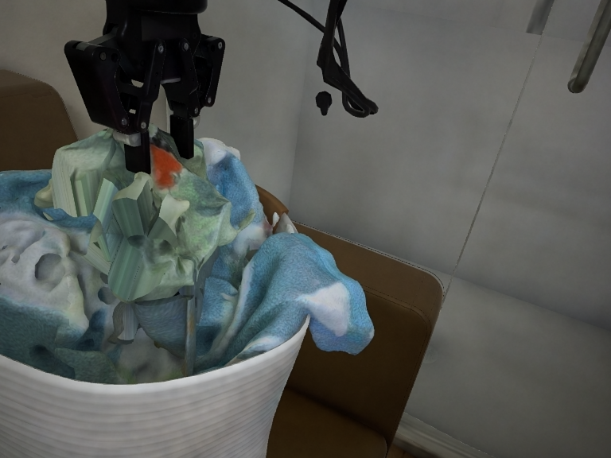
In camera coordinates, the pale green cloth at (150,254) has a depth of 34.8 centimetres.
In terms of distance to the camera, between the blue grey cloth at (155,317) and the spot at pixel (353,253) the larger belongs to the spot at pixel (353,253).
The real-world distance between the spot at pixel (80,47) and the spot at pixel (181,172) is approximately 12.3 centimetres.
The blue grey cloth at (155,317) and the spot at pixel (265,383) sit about 9.9 centimetres from each other.
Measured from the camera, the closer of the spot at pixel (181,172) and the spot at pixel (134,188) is the spot at pixel (134,188).
